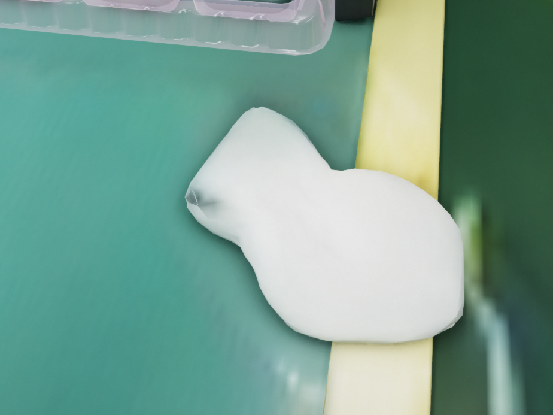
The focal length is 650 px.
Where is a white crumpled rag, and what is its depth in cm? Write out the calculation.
Pixel: (277, 205)
Opposite edges: (196, 174), (462, 314)
Size in the image = √((462 − 196)² + (314 − 174)²) = 301 px
Actual size ≈ 10.7 cm
Distance = focal length × actual size ÷ size in the image = 650 × 10.7 ÷ 301 = 23.1 cm
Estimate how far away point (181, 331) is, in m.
0.225
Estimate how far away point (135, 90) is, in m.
0.298
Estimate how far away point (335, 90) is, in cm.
28.8
